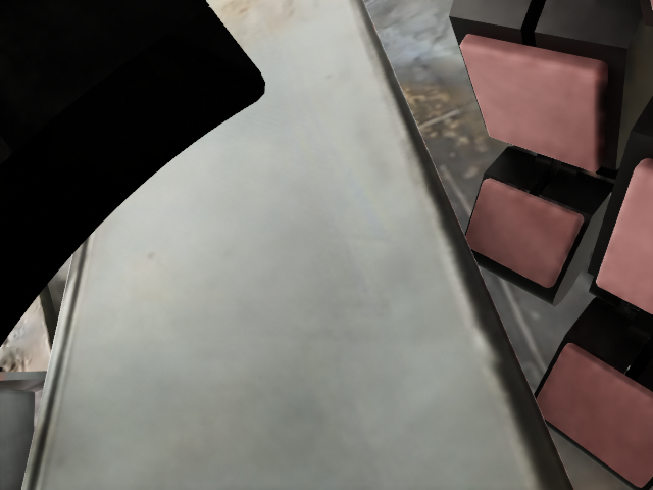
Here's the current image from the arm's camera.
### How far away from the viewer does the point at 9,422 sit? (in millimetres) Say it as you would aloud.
one hundred nine millimetres

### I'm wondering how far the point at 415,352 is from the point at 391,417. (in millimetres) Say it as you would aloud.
twelve millimetres

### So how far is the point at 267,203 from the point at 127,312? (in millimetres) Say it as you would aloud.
forty-two millimetres

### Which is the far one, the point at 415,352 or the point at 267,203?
the point at 267,203

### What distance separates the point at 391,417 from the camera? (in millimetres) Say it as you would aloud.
seventy-five millimetres

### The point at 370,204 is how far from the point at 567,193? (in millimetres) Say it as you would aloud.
forty-four millimetres

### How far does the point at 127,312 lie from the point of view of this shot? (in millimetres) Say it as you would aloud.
one hundred six millimetres

